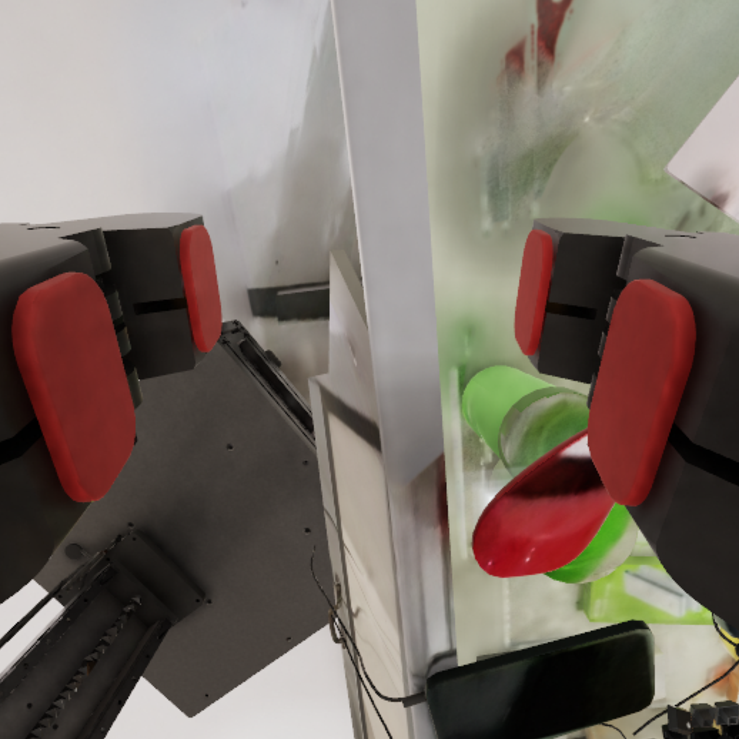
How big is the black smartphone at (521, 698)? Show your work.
Physical size ≈ 17.1 cm
Opposite edges: (433, 724), (654, 661)
Apparent size = √((654 - 433)² + (724 - 661)²) = 230 px
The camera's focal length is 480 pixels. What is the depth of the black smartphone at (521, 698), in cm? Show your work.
Distance from the camera = focal length × physical size / apparent size = 480 × 17.1 / 230 = 35.7 cm
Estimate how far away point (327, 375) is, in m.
0.479
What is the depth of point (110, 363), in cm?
8.4
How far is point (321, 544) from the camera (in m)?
0.800
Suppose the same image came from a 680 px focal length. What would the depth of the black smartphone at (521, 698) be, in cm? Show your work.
Distance from the camera = focal length × physical size / apparent size = 680 × 17.1 / 230 = 50.6 cm
